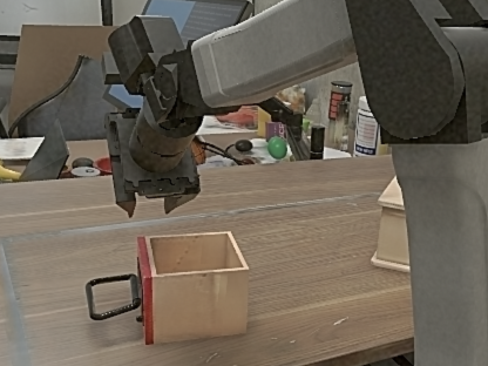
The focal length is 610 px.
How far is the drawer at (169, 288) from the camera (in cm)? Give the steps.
Real size ~ 19.8 cm
Endpoints: (85, 293), (248, 284)
Apparent size = sqrt((248 - 85)**2 + (293 - 284)**2) = 163 px
Depth = focal length * real size / apparent size = 610 * 19.8 / 163 = 74.1 cm
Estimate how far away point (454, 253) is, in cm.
37.2
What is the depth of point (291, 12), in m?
0.423
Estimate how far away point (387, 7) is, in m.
0.342
